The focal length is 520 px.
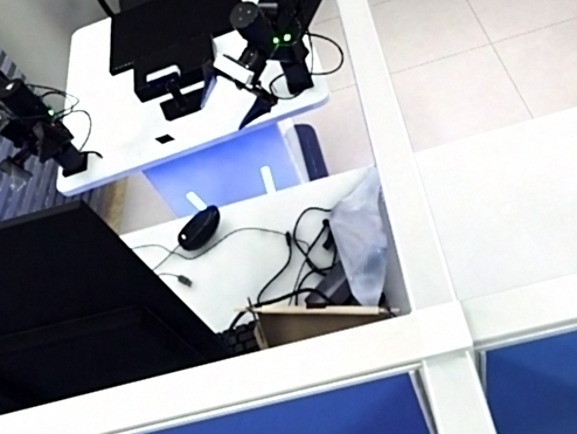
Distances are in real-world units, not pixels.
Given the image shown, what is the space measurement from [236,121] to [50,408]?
3.276ft

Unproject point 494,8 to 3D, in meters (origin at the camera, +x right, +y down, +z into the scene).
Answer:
(0.987, -0.971, 2.496)

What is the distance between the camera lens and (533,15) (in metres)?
2.378

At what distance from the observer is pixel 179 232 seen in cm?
107.6

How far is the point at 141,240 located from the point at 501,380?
2.973 feet

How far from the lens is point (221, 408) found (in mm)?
347

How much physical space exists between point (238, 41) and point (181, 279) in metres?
0.770

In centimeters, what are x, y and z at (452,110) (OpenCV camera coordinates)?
(68.9, -43.1, 215.9)

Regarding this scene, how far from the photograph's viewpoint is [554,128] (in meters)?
0.980

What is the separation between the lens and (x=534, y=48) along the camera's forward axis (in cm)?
224.0

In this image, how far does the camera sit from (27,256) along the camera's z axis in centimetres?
49.6

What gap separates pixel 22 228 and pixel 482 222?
2.341 ft

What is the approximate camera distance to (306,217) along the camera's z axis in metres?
1.037

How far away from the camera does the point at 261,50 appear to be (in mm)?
1136

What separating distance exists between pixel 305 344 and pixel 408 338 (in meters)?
0.069

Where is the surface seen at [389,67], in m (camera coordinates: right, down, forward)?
(0.482, -0.681, 2.466)

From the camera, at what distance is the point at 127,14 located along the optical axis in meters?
1.742
